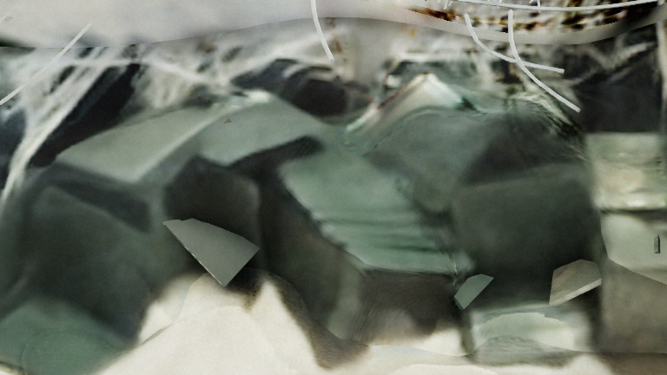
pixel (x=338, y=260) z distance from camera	37.0 centimetres
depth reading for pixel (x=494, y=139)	37.3 centimetres
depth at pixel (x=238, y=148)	37.7 centimetres
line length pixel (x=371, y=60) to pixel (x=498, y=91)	5.2 centimetres
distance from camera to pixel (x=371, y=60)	42.9 centimetres
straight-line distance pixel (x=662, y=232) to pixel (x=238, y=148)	14.7 centimetres
